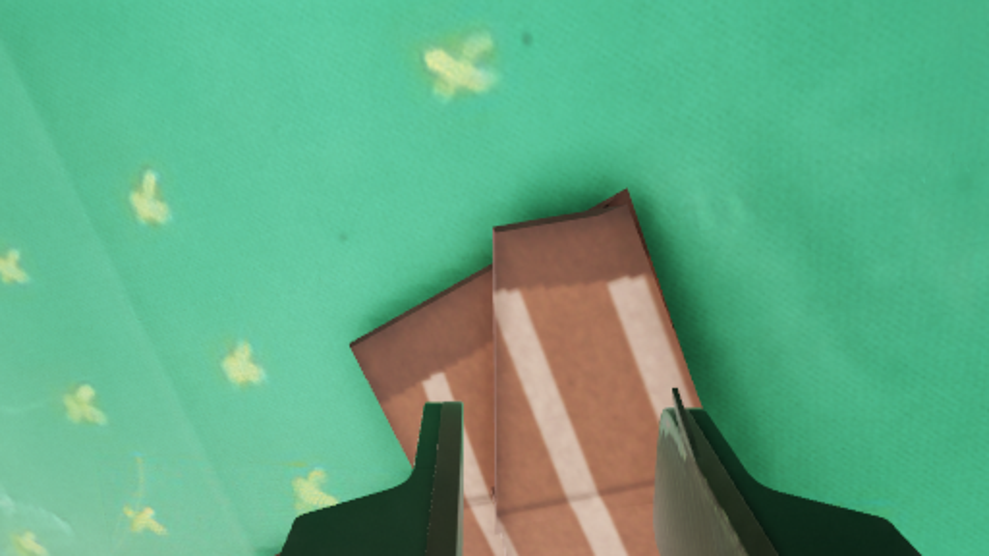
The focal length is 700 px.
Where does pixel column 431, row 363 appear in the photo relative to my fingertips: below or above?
above

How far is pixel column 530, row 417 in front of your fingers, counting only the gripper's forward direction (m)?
0.052m

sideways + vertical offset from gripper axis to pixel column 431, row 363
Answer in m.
left 0.025m / down 0.011m

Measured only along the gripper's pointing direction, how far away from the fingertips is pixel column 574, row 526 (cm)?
5.0cm

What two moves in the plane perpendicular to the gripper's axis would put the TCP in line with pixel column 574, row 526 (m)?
right 0.009m / down 0.045m

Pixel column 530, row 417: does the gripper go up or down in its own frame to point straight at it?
down

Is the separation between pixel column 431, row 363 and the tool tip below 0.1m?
yes

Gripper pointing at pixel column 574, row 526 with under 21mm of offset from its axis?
no

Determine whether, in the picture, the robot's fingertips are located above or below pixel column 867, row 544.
above

